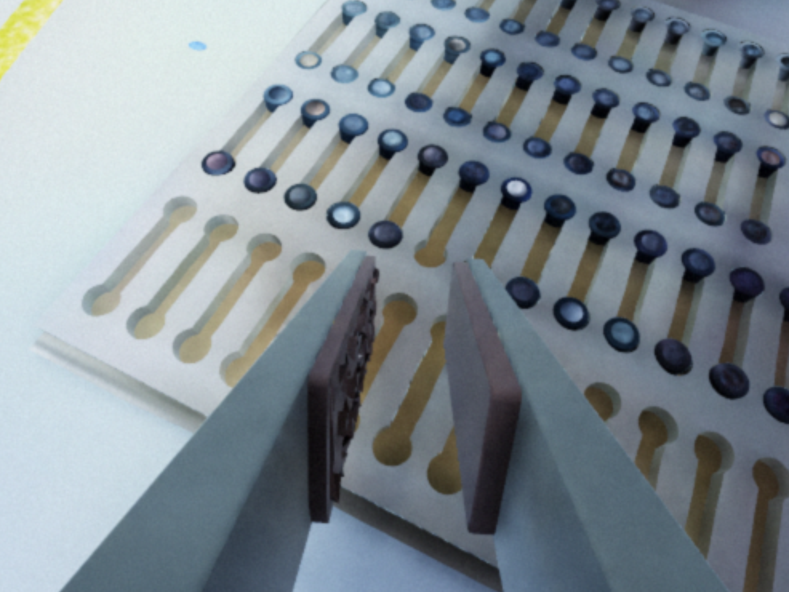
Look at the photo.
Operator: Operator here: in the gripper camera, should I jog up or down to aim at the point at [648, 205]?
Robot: Up
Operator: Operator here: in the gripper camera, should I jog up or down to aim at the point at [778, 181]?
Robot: Up
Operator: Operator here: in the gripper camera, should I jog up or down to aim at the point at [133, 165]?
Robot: Up
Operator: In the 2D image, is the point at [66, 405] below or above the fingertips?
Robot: Below
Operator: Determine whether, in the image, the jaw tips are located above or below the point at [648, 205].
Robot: Below
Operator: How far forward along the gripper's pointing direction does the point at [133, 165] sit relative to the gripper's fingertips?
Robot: 7.4 centimetres
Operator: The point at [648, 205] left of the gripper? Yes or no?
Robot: No
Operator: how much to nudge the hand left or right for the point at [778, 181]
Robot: Right by 12.9 centimetres
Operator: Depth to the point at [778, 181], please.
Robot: 15.9 centimetres
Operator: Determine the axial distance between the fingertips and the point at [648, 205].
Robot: 6.8 centimetres
